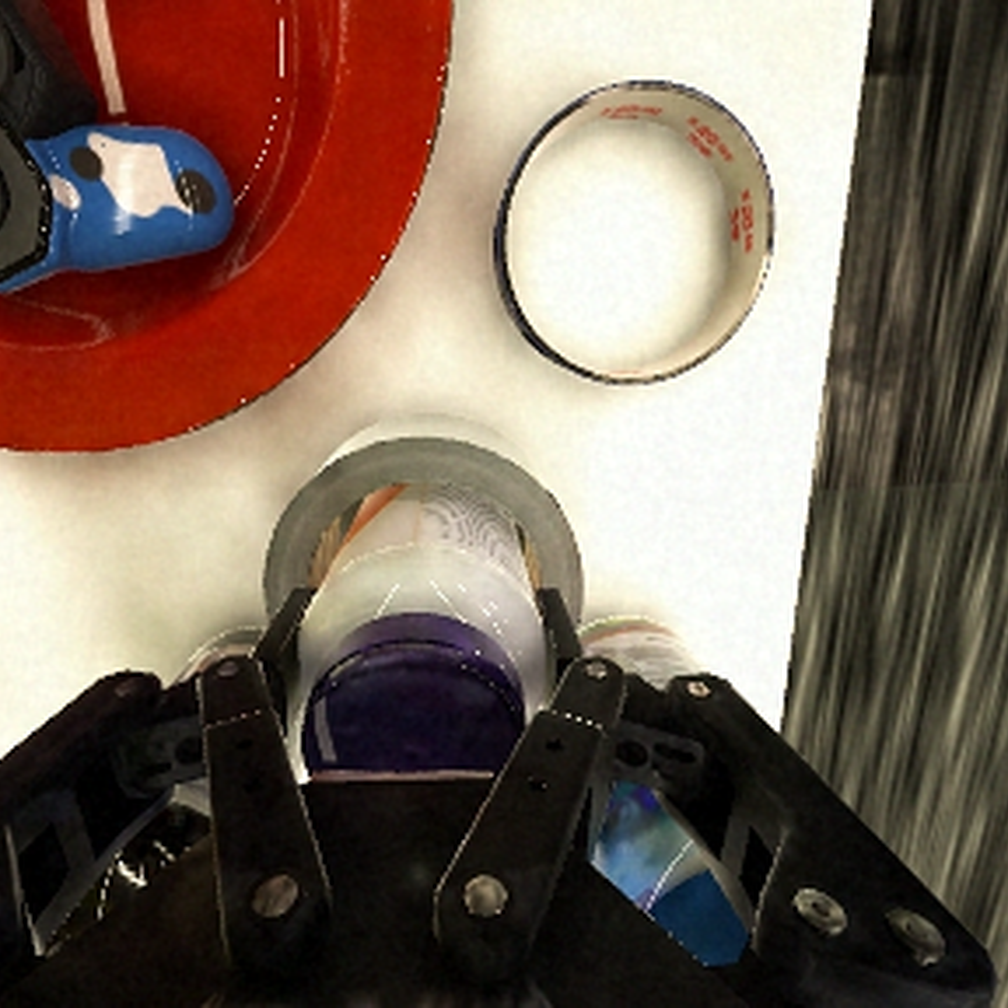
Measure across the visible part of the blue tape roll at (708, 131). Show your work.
Actual size: about 8.7 cm
Edges: (514, 170), (759, 292)
Size in pixels = sqrt((759 - 514)^2 + (292 - 170)^2) = 274 px
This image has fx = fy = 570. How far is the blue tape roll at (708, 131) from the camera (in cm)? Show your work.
Distance from the camera = focal length * actual size / size in pixels = 570 * 8.7 / 274 = 18.1 cm
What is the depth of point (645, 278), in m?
0.202
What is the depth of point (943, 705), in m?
1.125
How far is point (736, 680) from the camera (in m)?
0.249
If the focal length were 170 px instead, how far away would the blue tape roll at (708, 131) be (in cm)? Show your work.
Distance from the camera = focal length * actual size / size in pixels = 170 * 8.7 / 274 = 5.4 cm
